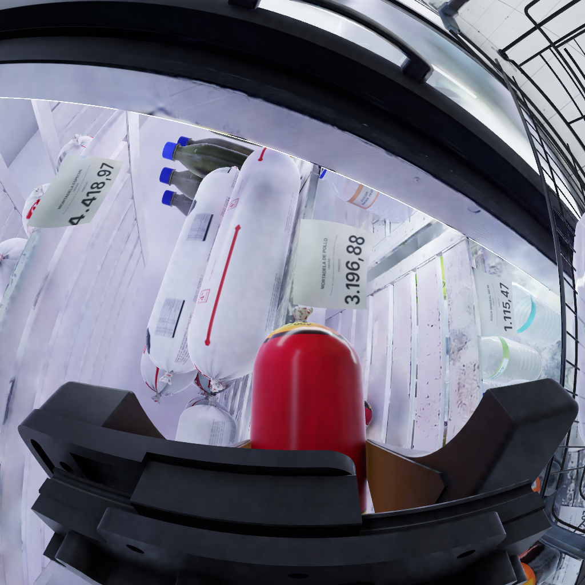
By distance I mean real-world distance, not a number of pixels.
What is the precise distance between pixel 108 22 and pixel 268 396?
0.376 meters

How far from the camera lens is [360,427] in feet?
0.442

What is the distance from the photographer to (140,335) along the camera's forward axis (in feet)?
2.102

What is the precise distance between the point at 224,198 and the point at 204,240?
6.4cm

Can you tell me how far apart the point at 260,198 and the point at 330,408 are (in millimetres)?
230

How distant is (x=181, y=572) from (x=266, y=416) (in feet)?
0.362

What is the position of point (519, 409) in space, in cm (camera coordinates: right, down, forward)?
(3.9, 2.0, 3.9)

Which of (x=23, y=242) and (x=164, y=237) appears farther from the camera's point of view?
(x=164, y=237)

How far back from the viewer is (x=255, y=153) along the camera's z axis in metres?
0.334

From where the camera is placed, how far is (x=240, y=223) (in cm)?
28.3

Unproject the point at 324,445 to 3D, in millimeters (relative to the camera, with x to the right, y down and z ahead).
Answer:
(14, 67, 120)

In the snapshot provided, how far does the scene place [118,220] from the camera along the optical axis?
1.262ft

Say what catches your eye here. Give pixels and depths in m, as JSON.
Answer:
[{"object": "long white sausage", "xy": [221, 308], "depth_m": 0.245}, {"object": "black wire shopping cart", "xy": [447, 11], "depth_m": 0.349}]

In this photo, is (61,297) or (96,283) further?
(96,283)

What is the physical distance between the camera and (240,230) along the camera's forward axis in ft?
0.916

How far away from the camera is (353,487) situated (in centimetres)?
3.2

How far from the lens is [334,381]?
0.446ft

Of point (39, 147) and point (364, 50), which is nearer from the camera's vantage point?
point (364, 50)
